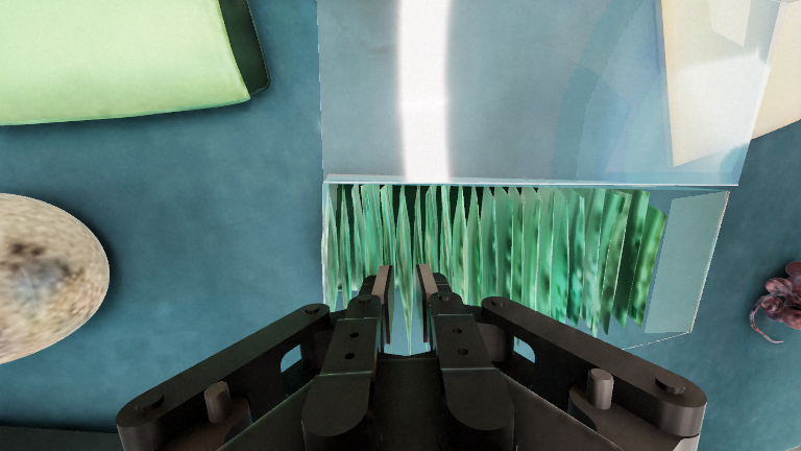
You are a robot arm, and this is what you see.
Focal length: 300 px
Input: For the spot at pixel [266, 110], what's the left/right correction for the gripper?
A. 9.3 cm to the left B. 9.3 cm to the right
Output: A
Input: Determine the lateral and vertical displacement of the end effector required to align it with the spot at pixel [48, 368] in the tool frame.
A. 25.1 cm to the right, 8.1 cm down B. 25.1 cm to the right, 8.1 cm up C. 25.1 cm to the left, 8.1 cm up D. 25.1 cm to the left, 8.1 cm down
Output: D
Input: distance gripper fingertips→the spot at pixel [709, 275]?
A. 51.3 cm B. 36.4 cm
Output: B
Input: tcp to the spot at pixel [266, 110] along the approach axis, how far
A. 10.6 cm B. 7.5 cm C. 3.8 cm D. 5.4 cm
Output: B
Input: How far does the TCP still need to travel forward to reach the level of the spot at pixel [48, 368]?
A. 2.7 cm B. 4.5 cm
Output: B
